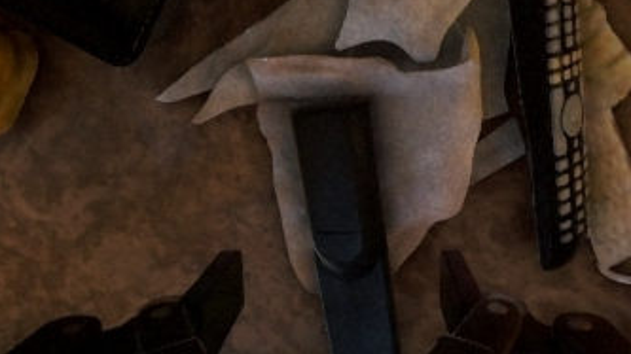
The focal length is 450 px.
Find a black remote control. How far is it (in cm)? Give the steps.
Location: (374, 341)
Endpoints: (311, 239), (386, 226)
Size in the image = √((386 - 311)² + (239 - 226)²) = 76 px
True size ≈ 4.8 cm
Distance from the camera = focal length × true size / size in the image = 450 × 4.8 / 76 = 28.4 cm
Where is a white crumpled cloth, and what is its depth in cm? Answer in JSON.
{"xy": [408, 21], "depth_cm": 22.3}
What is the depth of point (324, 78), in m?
0.25
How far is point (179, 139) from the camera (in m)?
0.31
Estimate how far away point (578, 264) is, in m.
0.32
